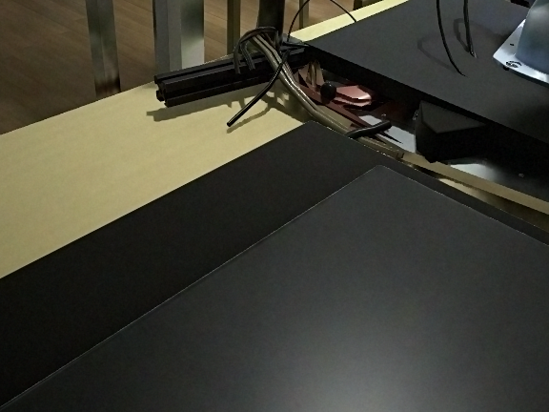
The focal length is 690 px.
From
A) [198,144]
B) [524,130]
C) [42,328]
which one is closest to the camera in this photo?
[42,328]

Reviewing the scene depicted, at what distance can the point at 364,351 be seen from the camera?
31.5 cm

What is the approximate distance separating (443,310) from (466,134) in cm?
33.2

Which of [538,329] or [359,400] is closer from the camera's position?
[359,400]

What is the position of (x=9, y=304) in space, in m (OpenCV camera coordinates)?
(-0.134, 0.050, 0.355)

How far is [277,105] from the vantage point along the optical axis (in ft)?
2.44

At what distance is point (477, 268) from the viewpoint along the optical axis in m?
0.37

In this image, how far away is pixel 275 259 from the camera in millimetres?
365

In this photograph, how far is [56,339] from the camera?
33.8 cm

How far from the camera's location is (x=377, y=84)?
27.67 inches

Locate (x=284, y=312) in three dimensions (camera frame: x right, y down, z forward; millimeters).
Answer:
(5, 51, 333)

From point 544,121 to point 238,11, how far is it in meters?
1.58

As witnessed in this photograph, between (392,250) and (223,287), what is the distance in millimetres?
97

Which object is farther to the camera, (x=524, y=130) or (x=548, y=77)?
(x=548, y=77)

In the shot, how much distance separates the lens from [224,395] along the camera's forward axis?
0.29 metres

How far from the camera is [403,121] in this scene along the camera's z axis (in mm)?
705

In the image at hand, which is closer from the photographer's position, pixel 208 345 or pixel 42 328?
pixel 208 345

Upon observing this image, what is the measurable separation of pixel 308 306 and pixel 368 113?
41.2 cm

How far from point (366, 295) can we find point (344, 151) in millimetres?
172

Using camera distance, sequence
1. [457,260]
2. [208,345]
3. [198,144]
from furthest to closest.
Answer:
1. [198,144]
2. [457,260]
3. [208,345]

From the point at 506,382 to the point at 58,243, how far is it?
362 mm

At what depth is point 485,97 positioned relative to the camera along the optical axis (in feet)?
2.19

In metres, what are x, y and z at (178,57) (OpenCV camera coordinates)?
(-0.341, -0.528, 2.471)
